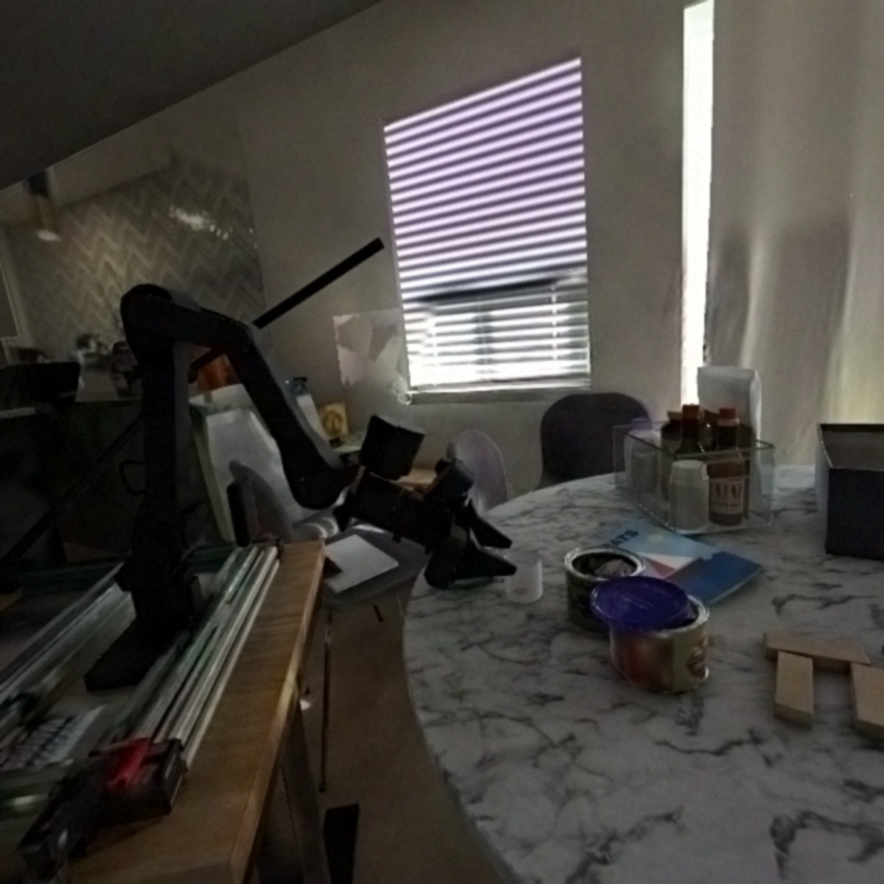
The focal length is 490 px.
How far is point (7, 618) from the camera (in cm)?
74.6
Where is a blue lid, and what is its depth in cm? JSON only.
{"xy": [658, 609], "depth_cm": 44.2}
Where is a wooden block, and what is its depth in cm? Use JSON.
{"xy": [799, 694], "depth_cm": 39.9}
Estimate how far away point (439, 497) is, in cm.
57.0
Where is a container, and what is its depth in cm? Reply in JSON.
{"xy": [678, 500], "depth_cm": 72.3}
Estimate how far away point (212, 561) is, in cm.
84.2
